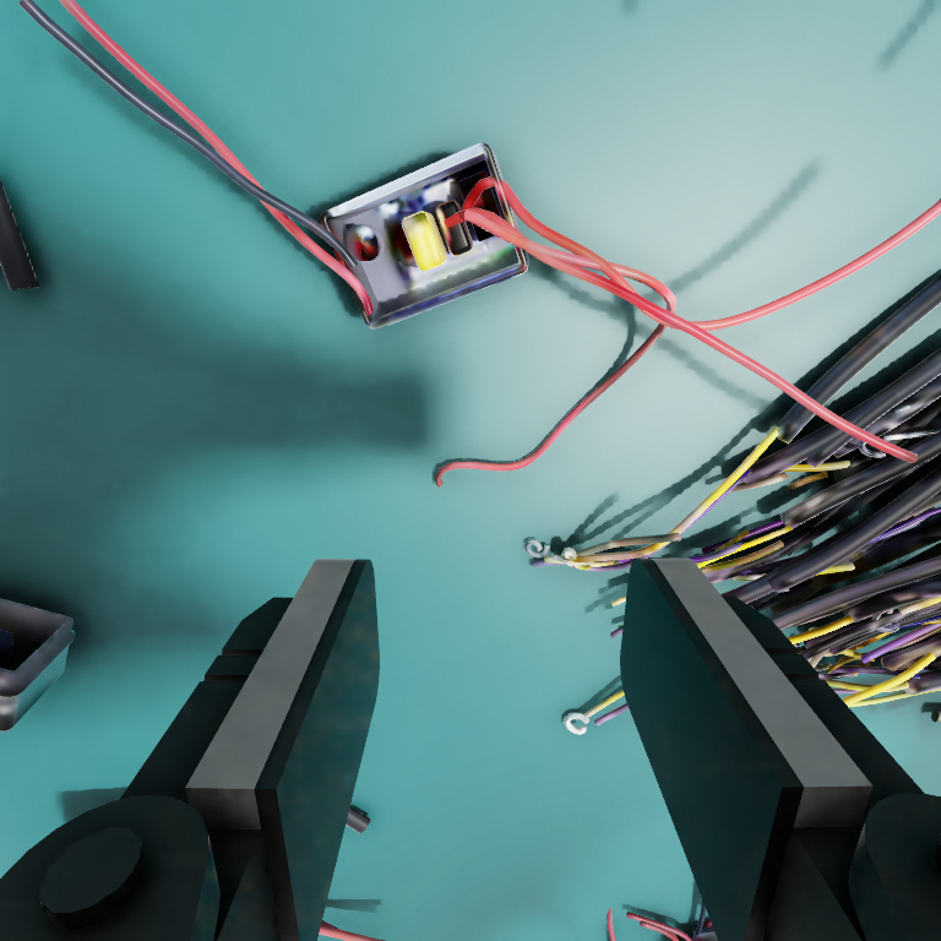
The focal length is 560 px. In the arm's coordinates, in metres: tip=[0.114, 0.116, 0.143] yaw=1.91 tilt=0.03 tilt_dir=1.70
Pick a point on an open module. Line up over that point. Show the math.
Open module: pixel (397, 230)
Going straight down, the gripper lands at: (477, 439)
Gap right in the image ≈ -0.019 m
Gap up in the image ≈ 0.053 m
Image right, in the arm's axes = (cos(yaw), sin(yaw)) = (cos(1.91), sin(1.91)) = (-0.333, 0.943)
Image up, in the arm's axes = (-sin(yaw), cos(yaw)) = (-0.943, -0.333)
Move = gap right · image right + gap up · image up = -0.019 · (-0.333, 0.943) + 0.053 · (-0.943, -0.333) = (-0.044, -0.036) m
Target = tip + move = (0.114, 0.116) + (-0.044, -0.036) = (0.070, 0.080) m
Length of the move = √((-0.044)² + (-0.036)²) = 0.057 m
Already lined up (within 0.02 m)? 0.057 ≥ 0.02, so no
